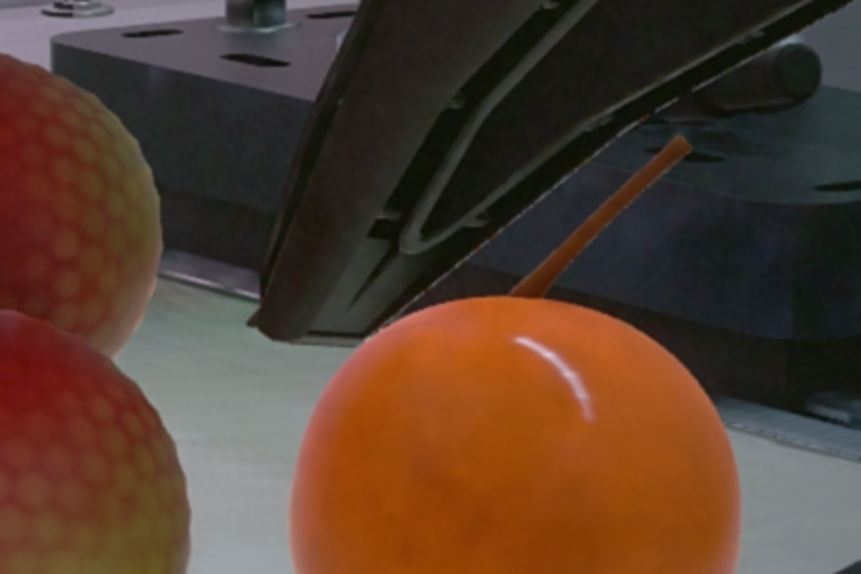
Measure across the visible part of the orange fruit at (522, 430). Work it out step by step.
Physical span ≈ 4.6 cm
Endpoints: (295, 463), (713, 403)
Apparent span = √((713 − 295)² + (463 − 403)²) = 422 px
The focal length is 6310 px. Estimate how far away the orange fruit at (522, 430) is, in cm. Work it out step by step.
Distance = focal length × physical span ÷ apparent span = 6310 × 4.6 ÷ 422 = 68.8 cm
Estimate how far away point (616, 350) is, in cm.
69.1
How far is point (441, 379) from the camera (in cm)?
68.6
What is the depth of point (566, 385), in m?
0.68
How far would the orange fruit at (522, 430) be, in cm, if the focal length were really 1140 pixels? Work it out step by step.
Distance = focal length × physical span ÷ apparent span = 1140 × 4.6 ÷ 422 = 12.4 cm
